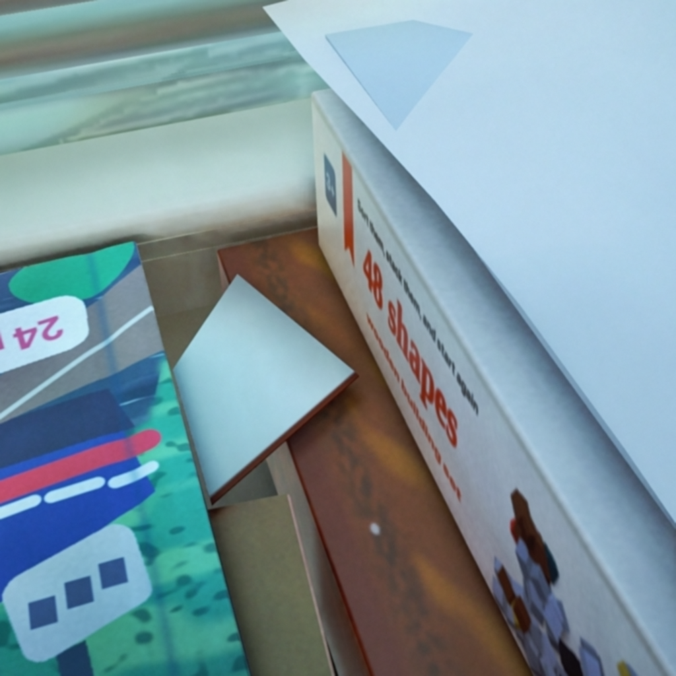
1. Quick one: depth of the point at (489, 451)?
7.1 inches
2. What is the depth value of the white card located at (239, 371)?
9.5 inches
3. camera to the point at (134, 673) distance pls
7.1 inches
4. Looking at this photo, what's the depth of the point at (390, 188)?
8.7 inches
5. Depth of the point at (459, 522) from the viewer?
8.3 inches
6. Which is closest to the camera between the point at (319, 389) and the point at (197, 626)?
The point at (197, 626)
